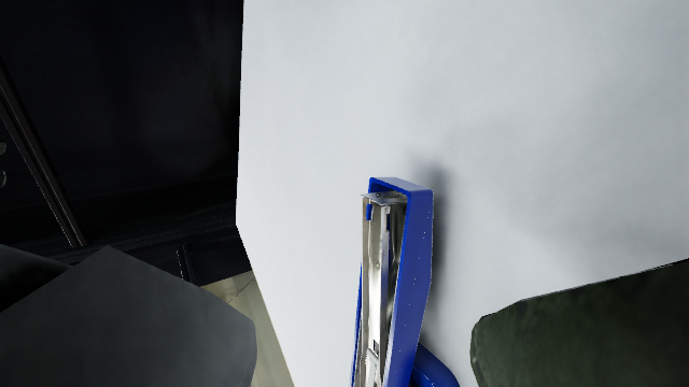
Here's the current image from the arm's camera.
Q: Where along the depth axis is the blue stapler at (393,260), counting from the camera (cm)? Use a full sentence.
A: Along the camera's viewing axis, the blue stapler at (393,260) is 14.3 centimetres out.
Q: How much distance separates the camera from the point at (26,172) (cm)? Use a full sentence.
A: From the viewpoint of this photo, the point at (26,172) is 112.4 centimetres away.
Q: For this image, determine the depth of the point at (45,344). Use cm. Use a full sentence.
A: The z-distance from the camera to the point at (45,344) is 2.5 centimetres.
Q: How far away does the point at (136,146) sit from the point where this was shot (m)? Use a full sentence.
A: Measured from the camera, the point at (136,146) is 1.230 metres away.
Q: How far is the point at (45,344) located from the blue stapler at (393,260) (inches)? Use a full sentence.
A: In the real scene, the point at (45,344) and the blue stapler at (393,260) are separated by 5.0 inches, point to point.
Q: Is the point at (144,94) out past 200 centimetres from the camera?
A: No.
